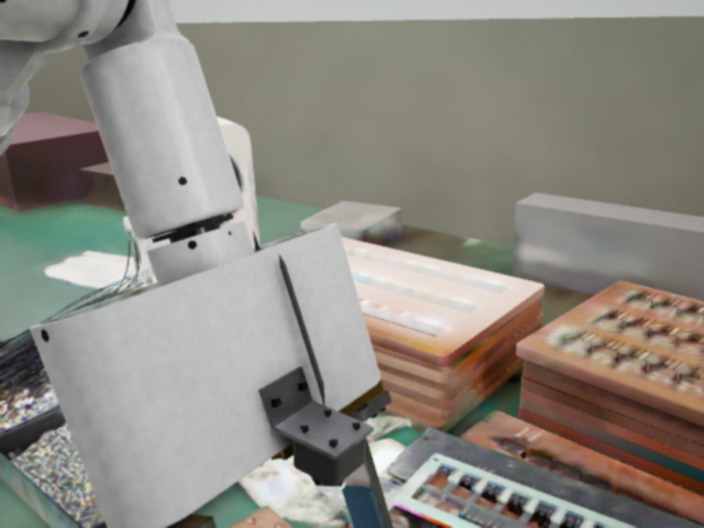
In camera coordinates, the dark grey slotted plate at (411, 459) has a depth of 564 mm.
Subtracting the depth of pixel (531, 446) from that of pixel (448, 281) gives 178 mm.
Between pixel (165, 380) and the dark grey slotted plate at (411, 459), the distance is 338 mm.
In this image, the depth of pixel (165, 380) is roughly 270 mm.
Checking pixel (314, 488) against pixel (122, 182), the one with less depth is pixel (122, 182).
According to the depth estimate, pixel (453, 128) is 1123 mm from the camera.
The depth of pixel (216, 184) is 302 mm.
